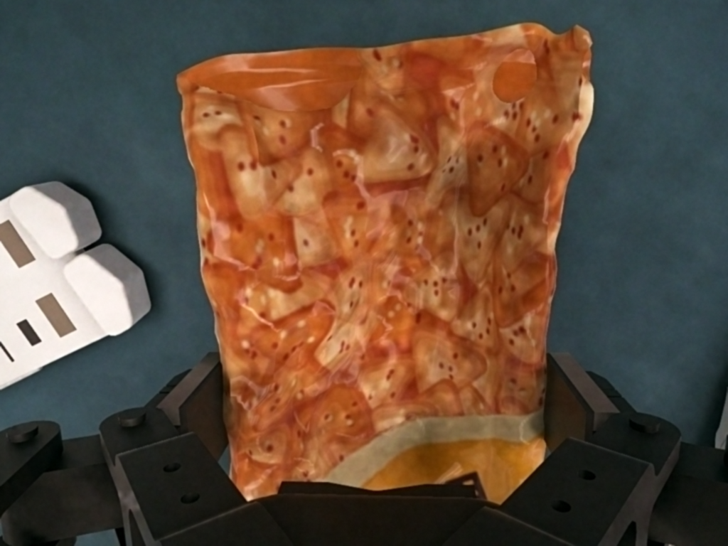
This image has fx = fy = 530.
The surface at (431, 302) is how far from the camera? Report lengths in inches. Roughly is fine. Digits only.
6
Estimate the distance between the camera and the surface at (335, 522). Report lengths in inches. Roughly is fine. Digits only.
3
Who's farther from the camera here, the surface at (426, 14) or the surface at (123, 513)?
surface at (426, 14)
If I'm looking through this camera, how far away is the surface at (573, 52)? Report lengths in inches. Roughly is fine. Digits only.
4
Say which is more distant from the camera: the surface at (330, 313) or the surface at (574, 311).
surface at (574, 311)
